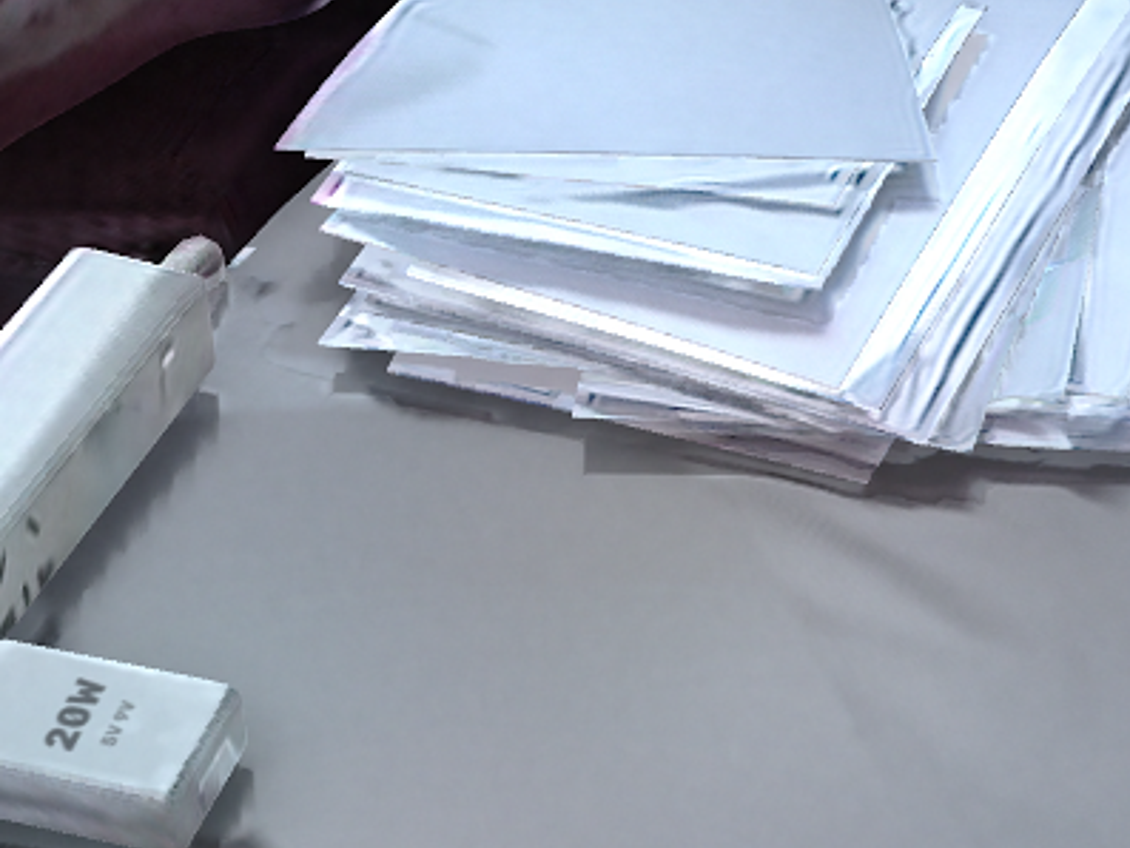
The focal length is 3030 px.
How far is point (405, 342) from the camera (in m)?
0.739
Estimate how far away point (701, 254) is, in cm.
73.0
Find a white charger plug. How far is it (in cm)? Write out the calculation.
Location: (69, 707)
Endpoints: (94, 839), (129, 663)
Apparent span = sqrt((129 - 94)**2 + (839 - 663)**2) = 179 px
True span ~ 3.9 cm
Depth = focal length * true span / apparent span = 3030 * 3.9 / 179 = 66.0 cm
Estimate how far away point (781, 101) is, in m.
0.776
